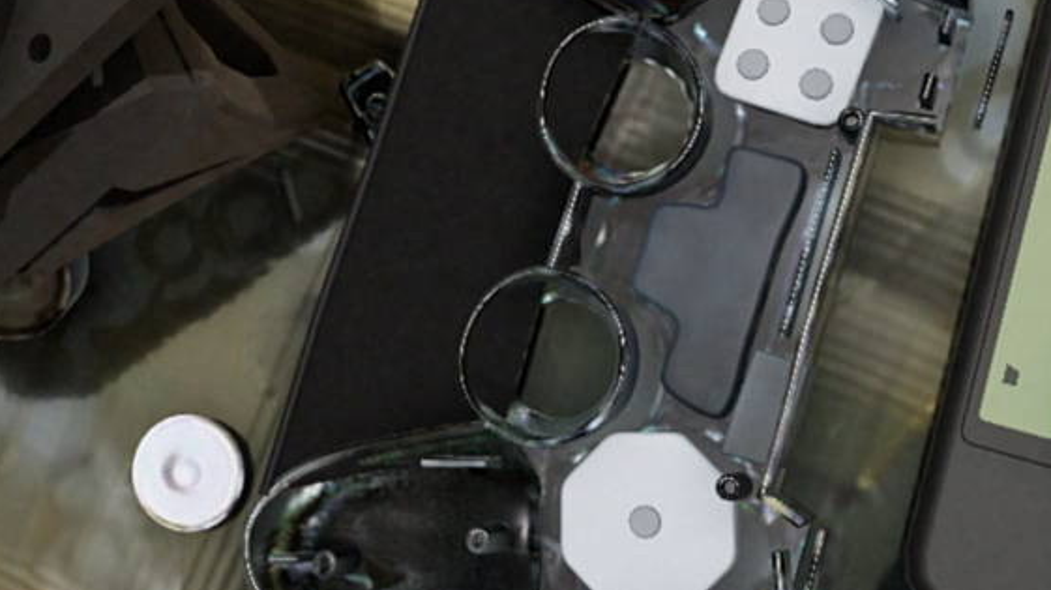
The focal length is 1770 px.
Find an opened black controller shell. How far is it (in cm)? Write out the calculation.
Pixel: (802, 14)
Edge pixels: (365, 159), (831, 308)
Size in the image = sqrt((831 - 365)^2 + (308 - 159)^2) = 489 px
Physical size: about 8.0 cm
Depth = focal length * physical size / size in the image = 1770 * 8.0 / 489 = 29.0 cm
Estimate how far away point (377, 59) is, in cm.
34.1
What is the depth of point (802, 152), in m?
0.305
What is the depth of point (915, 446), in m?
0.297
